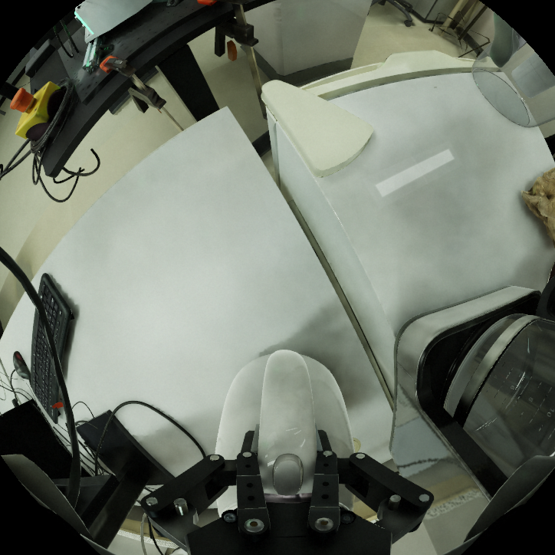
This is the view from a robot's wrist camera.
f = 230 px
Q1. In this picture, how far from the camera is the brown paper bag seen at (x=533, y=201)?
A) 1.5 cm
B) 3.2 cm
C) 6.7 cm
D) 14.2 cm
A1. D) 14.2 cm

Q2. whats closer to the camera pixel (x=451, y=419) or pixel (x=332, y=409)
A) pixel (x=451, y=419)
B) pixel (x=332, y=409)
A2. A) pixel (x=451, y=419)

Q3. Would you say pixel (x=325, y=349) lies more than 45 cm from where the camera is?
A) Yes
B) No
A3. B) No

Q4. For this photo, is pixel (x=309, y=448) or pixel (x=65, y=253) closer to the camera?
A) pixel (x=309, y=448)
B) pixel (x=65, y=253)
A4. A) pixel (x=309, y=448)

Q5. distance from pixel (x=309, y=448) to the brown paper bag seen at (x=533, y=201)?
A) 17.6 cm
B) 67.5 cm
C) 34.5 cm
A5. C) 34.5 cm

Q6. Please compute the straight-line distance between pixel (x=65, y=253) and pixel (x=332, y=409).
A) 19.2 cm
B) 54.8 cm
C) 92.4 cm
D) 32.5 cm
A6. B) 54.8 cm

